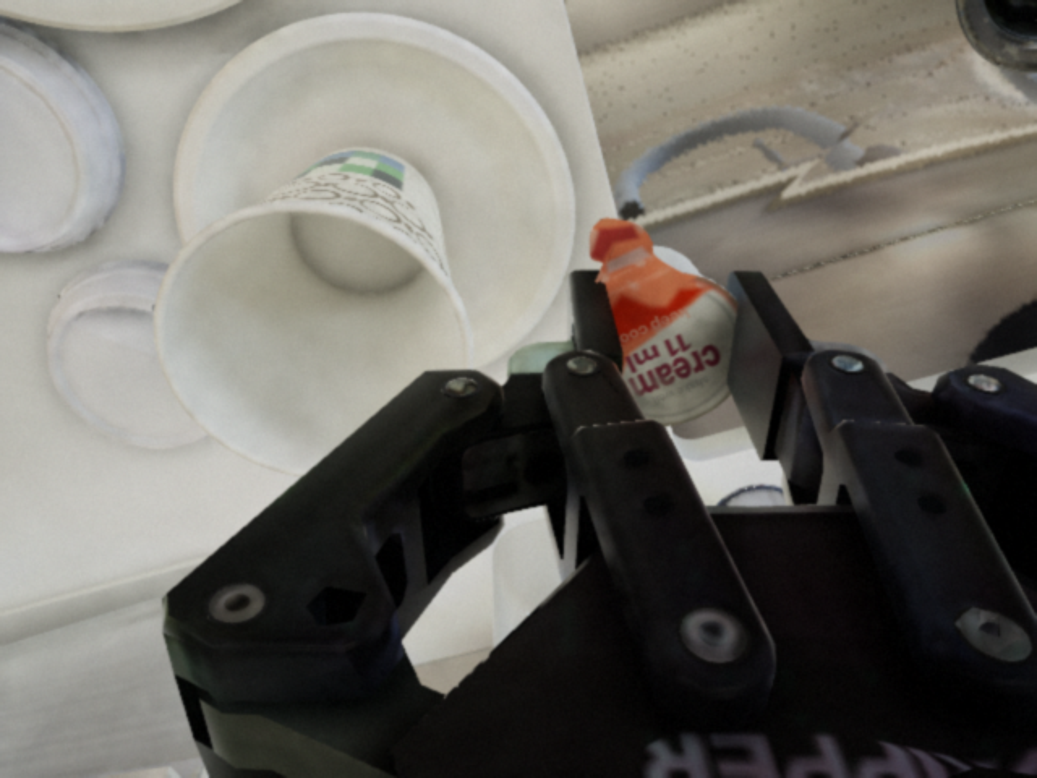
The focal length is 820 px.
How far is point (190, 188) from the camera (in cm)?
30.7
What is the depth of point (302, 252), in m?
0.33
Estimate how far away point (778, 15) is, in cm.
45.8
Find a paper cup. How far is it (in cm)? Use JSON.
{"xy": [334, 318], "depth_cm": 31.9}
